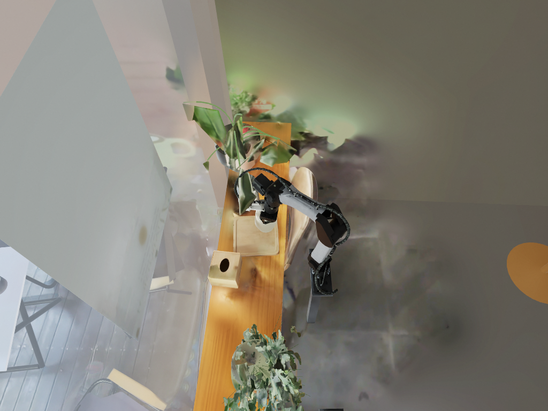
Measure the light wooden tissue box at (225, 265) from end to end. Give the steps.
Real span ~ 14.6 cm
Endpoints: (223, 286), (227, 251)
Span in pixels = sqrt((227 - 223)**2 + (286 - 251)**2) = 35 px
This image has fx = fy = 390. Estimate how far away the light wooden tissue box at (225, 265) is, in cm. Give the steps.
Depth = focal length * real span / span in pixels = 390 * 14.6 / 35 = 162.7 cm
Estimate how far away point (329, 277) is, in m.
1.640
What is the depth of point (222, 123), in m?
1.581
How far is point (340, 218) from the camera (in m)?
1.297
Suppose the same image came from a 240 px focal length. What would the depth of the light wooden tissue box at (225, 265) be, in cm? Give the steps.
Depth = focal length * real span / span in pixels = 240 * 14.6 / 35 = 100.1 cm
